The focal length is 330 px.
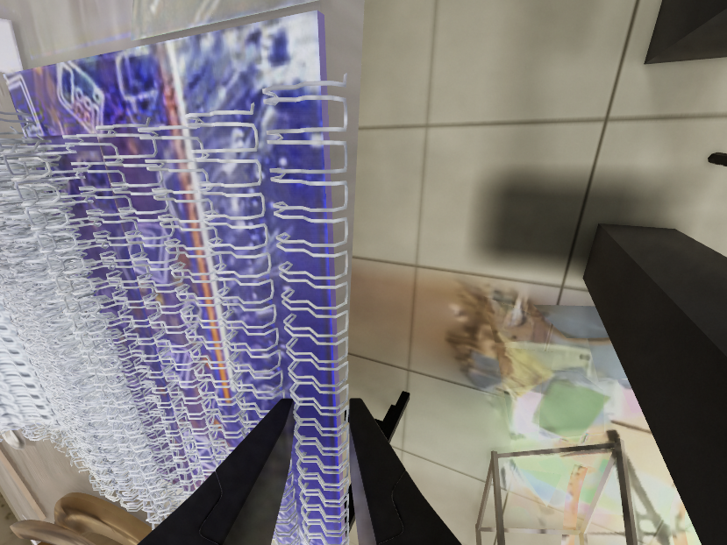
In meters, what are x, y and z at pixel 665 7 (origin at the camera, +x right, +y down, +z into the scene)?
(0.544, -0.478, 0.645)

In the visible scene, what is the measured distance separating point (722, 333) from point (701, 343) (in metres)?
0.021

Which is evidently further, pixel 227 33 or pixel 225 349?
pixel 225 349

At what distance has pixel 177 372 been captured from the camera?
0.140 m

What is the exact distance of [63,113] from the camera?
0.114 m

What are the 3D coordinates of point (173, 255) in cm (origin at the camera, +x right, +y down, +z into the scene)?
(-6.9, -0.6, 11.5)

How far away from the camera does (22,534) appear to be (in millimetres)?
275

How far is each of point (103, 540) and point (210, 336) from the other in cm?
32.5

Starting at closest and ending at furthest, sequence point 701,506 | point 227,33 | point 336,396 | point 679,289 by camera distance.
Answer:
point 227,33, point 336,396, point 701,506, point 679,289

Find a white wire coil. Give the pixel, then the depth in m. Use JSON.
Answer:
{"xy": [291, 130], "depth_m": 0.073}

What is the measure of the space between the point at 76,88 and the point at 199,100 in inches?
2.20

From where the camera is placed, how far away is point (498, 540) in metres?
0.951

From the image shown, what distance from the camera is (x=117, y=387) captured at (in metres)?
0.141

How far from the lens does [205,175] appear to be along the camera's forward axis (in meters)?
0.096

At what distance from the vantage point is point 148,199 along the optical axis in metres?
0.111

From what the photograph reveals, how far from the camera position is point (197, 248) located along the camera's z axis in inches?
3.86

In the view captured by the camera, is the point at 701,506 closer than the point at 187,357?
No

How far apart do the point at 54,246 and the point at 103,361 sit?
0.176ft
